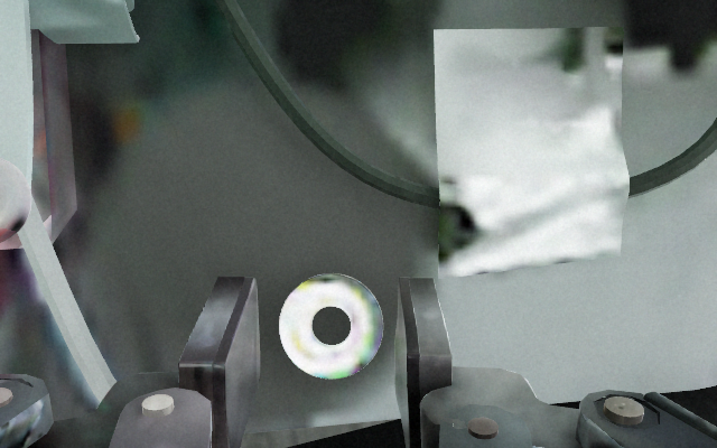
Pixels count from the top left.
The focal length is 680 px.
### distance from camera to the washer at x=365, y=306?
Approximately 14.8 centimeters.

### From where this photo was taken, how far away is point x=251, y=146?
Approximately 15.1 centimeters.

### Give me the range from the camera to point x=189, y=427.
Approximately 9.0 centimeters.

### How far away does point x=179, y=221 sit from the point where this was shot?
Approximately 15.1 centimeters.

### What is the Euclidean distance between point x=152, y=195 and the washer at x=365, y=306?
Approximately 5.3 centimeters.

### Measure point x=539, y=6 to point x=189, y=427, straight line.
Approximately 11.5 centimeters.

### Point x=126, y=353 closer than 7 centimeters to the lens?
No.

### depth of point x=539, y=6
Approximately 15.1 centimeters.

